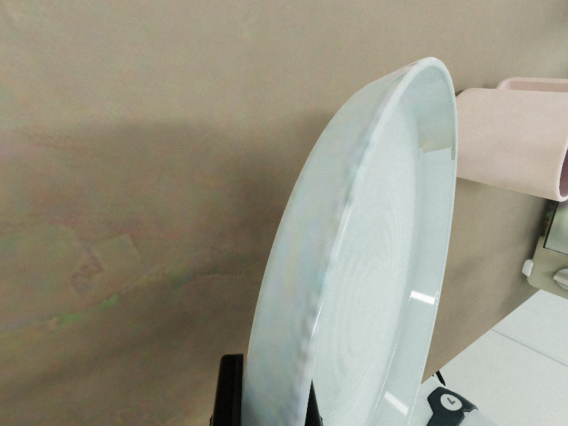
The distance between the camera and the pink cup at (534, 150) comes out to 30.1 cm.
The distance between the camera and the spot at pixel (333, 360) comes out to 14.1 cm.
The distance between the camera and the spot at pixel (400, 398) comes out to 21.9 cm.
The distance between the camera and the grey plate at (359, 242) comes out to 14.5 cm.
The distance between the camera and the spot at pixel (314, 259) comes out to 8.2 cm.
